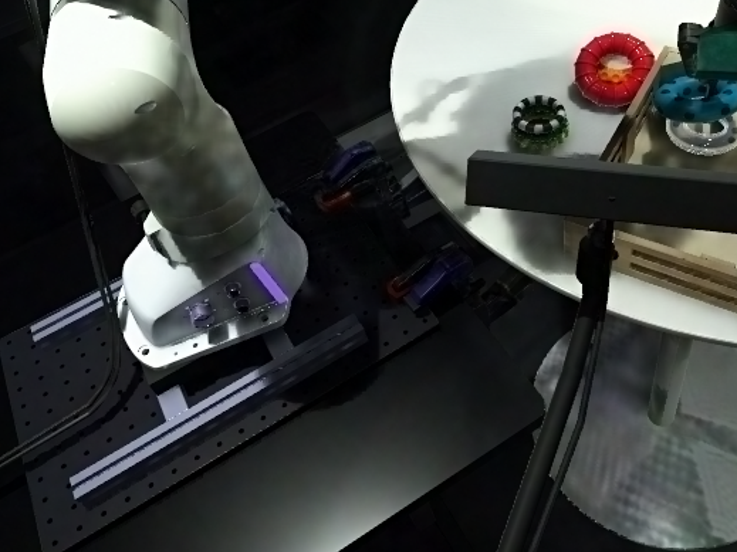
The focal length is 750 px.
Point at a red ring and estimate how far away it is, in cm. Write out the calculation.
Pixel: (585, 60)
Edge pixels: (591, 100), (630, 35)
Apparent size = √((630 - 591)² + (100 - 35)²) = 76 px
Physical size ≈ 9.1 cm
Depth = focal length × physical size / apparent size = 750 × 9.1 / 76 = 89.8 cm
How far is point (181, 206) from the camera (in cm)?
71.0
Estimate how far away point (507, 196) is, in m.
0.456
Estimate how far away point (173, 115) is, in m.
0.563
